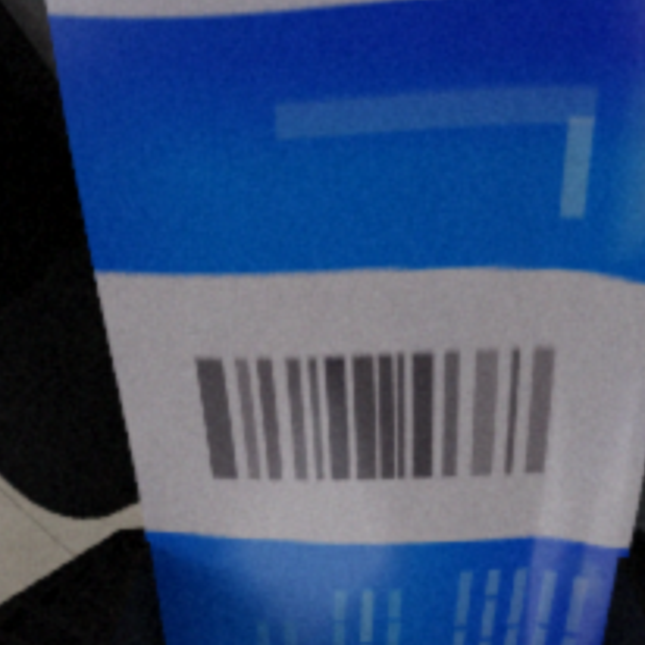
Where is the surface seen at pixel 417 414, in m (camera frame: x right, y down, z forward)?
(0.010, 0.010, 0.088)

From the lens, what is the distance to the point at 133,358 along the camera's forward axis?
88 mm

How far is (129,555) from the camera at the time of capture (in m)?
0.094

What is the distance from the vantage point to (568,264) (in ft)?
0.268

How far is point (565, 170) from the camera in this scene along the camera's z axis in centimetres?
7.9

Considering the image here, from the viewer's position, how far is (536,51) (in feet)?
0.248

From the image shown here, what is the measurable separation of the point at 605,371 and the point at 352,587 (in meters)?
0.039

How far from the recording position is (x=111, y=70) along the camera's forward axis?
0.078 metres

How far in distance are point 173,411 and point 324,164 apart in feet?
0.100

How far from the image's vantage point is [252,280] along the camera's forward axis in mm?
83

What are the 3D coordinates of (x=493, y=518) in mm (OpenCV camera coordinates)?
(20, 23, 92)

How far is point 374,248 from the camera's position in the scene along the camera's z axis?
0.268ft

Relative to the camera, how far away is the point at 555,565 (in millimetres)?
94

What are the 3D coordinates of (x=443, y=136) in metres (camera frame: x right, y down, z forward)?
(0.011, -0.016, 0.078)
